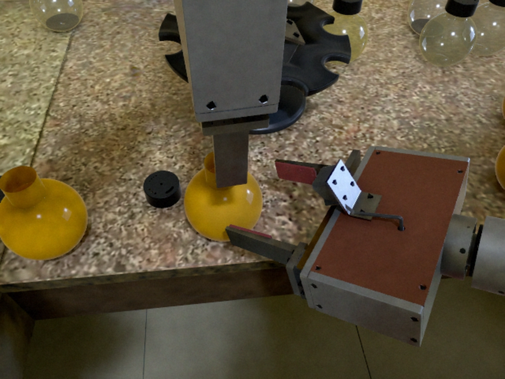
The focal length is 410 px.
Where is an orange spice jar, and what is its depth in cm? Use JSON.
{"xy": [55, 205], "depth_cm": 38.2}
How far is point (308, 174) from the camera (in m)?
0.394
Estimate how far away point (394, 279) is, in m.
0.269
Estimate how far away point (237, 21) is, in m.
0.172
